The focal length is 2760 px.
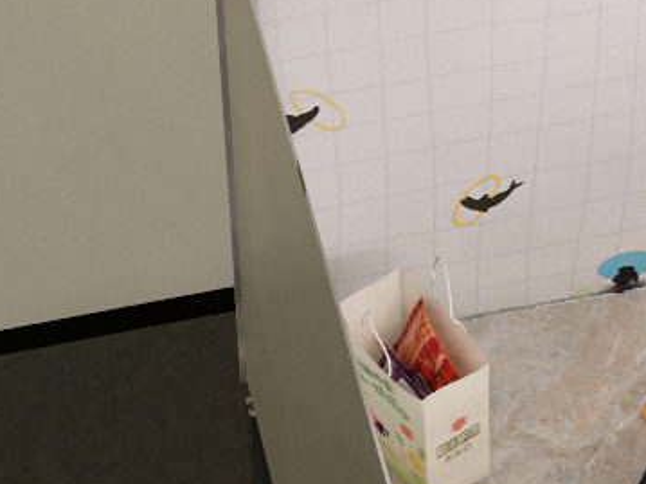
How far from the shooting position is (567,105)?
3.886 metres

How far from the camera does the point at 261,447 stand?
4.280 m

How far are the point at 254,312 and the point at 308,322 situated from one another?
64.1cm

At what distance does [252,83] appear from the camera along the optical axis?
3.398m

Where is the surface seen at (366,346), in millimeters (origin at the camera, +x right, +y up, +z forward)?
(62, -150, 3957)

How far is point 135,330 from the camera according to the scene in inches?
202.33

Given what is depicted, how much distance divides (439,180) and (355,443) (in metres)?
0.989

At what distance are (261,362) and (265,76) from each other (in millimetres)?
755

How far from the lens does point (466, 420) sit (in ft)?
12.573

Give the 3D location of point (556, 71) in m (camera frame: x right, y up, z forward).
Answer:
(0.324, 0.236, 3.827)

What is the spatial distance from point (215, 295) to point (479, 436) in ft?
4.324

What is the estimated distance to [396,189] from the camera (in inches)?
155.04

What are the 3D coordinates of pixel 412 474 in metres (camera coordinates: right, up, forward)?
(0.128, -0.329, 3.910)

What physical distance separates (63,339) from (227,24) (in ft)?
5.400

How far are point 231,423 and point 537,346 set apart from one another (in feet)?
3.331

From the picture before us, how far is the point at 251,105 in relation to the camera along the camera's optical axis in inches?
136.29

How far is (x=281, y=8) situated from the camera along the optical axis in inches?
142.20

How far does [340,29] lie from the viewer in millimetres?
3668
